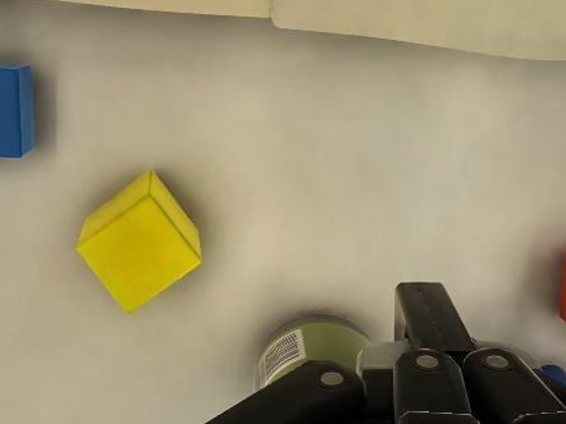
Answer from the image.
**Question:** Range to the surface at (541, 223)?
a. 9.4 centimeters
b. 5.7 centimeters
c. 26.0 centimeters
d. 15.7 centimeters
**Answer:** c. 26.0 centimeters

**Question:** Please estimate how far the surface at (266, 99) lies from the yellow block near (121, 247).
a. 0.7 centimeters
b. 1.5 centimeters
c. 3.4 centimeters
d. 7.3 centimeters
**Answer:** d. 7.3 centimeters

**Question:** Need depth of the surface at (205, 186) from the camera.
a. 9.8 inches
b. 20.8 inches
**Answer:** a. 9.8 inches

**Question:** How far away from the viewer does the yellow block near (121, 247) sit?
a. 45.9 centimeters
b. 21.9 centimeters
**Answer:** b. 21.9 centimeters

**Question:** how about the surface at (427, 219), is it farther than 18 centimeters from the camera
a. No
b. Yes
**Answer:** b. Yes

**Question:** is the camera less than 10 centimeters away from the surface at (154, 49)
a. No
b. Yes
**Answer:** a. No

